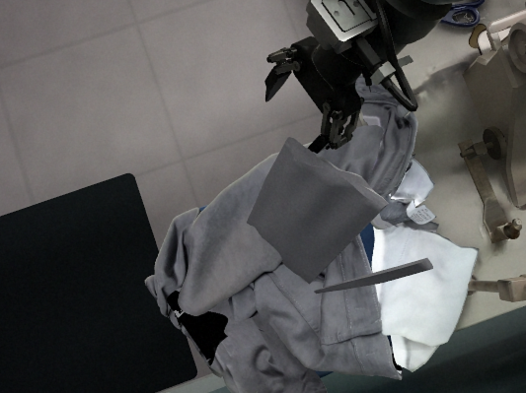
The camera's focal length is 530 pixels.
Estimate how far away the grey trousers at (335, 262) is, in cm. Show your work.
Actual size ~ 40.1 cm
Edge pixels: (205, 362), (434, 187)
Size in pixels = sqrt((434 - 205)**2 + (362 - 187)**2) = 288 px
Depth = focal length * actual size / size in pixels = 530 * 40.1 / 288 = 73.8 cm
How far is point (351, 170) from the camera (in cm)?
75.1
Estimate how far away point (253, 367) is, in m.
0.751
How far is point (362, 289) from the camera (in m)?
0.734
